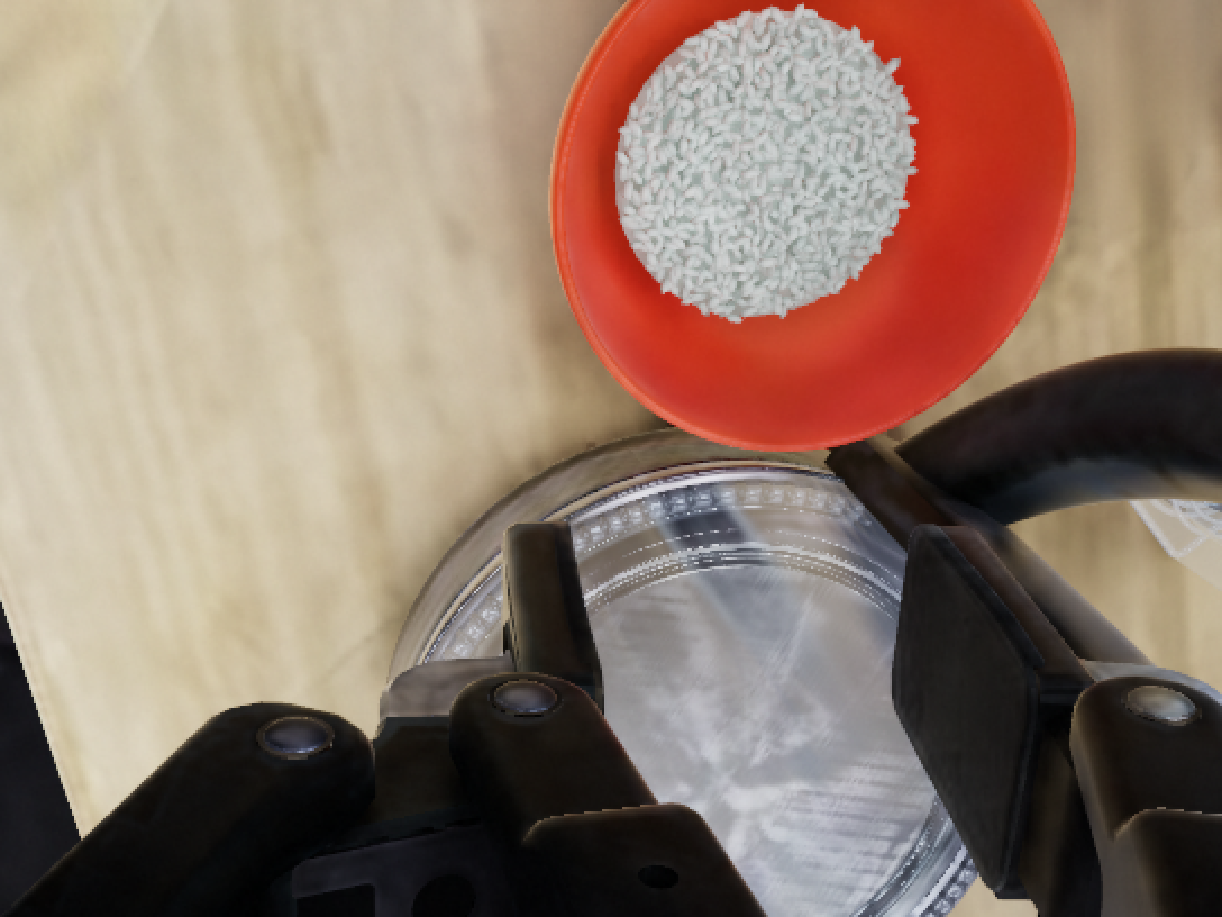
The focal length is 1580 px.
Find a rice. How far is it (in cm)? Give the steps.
Location: (746, 106)
Edge pixels: (674, 294), (859, 29)
Apparent span = √((859 − 674)² + (294 − 29)²) = 323 px
True span ≈ 6.8 cm
Distance = focal length × true span ÷ apparent span = 1580 × 6.8 ÷ 323 = 33.3 cm
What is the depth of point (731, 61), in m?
0.34
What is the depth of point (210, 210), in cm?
35.8
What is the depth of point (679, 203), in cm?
34.7
